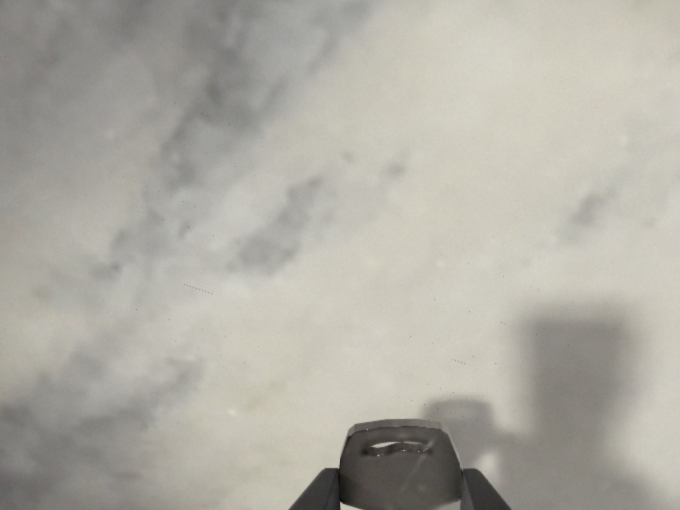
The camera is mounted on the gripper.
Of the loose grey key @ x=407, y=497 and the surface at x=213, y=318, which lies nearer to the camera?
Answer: The loose grey key @ x=407, y=497
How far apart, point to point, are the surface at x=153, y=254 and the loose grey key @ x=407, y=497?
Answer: 9.0 centimetres
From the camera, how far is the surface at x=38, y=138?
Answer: 14.9 centimetres
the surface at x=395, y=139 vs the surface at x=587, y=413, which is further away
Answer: The surface at x=587, y=413
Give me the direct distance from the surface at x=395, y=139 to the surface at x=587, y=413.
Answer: 9.6 centimetres
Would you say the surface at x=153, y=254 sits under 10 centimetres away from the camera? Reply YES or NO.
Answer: NO
